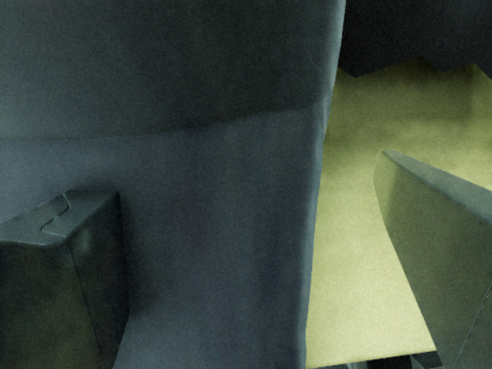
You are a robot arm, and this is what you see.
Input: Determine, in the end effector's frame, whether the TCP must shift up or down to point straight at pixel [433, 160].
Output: down
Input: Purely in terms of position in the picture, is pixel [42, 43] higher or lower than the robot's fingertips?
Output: higher
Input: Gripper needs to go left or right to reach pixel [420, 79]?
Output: right
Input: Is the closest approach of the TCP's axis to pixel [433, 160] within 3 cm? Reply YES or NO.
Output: NO
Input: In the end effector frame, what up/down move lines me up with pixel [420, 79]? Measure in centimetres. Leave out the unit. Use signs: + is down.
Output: -1.0
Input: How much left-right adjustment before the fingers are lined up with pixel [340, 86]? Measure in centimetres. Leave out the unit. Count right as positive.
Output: 3.0
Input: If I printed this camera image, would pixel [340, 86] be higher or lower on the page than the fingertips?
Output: higher
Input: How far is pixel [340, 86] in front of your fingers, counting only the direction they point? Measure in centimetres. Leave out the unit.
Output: 5.0
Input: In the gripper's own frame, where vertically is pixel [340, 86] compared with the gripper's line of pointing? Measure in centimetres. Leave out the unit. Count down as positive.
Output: -0.8
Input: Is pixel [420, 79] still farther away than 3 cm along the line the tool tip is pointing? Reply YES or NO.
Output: YES
